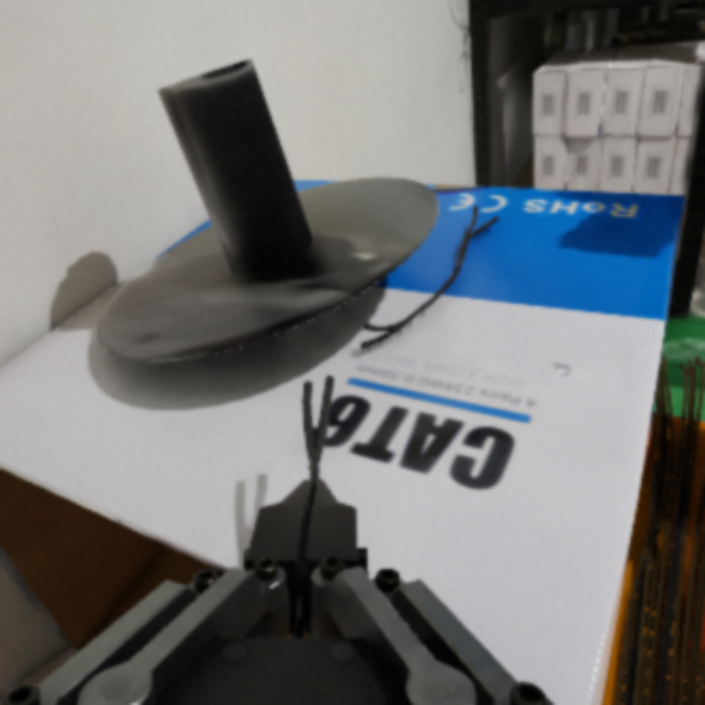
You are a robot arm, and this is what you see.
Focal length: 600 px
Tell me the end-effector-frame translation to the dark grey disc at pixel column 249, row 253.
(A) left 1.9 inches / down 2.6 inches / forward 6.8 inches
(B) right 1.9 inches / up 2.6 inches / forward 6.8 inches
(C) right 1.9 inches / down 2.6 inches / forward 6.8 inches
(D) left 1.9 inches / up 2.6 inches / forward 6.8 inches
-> (D) left 1.9 inches / up 2.6 inches / forward 6.8 inches
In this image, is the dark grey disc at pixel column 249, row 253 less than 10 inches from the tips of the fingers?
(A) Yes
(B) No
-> (A) Yes
